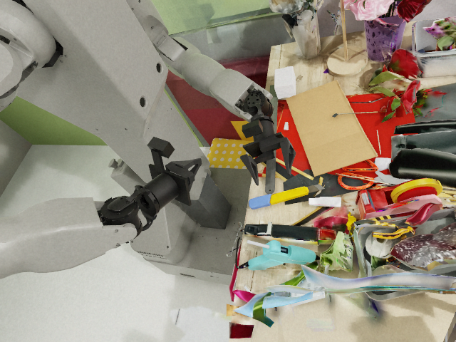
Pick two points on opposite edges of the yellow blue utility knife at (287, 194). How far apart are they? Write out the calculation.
True size ≈ 19.9 cm
Opposite edges: (248, 204), (322, 187)
Size in the image = √((322 - 248)² + (204 - 187)²) = 76 px
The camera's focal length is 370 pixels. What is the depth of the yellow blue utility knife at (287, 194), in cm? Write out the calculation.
Depth = focal length · true size / size in the image = 370 · 19.9 / 76 = 96.9 cm
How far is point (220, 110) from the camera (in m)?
1.763
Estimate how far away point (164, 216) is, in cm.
149.3
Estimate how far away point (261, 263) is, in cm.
85.8
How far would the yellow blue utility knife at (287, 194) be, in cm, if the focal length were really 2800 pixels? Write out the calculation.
Depth = focal length · true size / size in the image = 2800 · 19.9 / 76 = 733.2 cm
